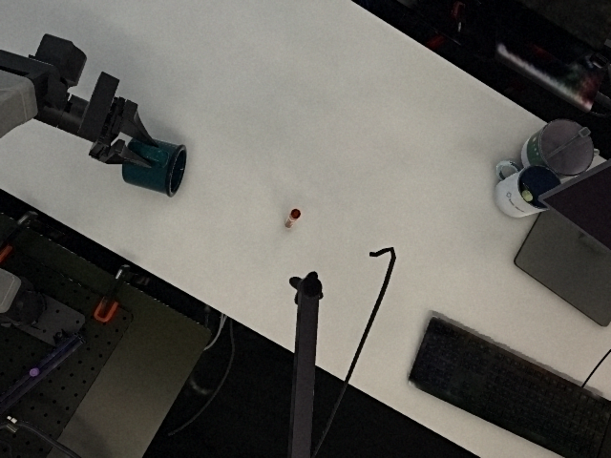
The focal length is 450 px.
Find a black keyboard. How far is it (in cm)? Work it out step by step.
Pixel: (572, 409)
Opposite edges: (419, 348), (603, 435)
Apparent size = √((603 − 419)² + (435 − 348)²) = 204 px
True size ≈ 45.1 cm
Depth = focal length × true size ÷ apparent size = 450 × 45.1 ÷ 204 = 99.5 cm
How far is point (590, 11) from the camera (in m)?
1.120
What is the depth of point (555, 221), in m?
1.039
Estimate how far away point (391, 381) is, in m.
0.928
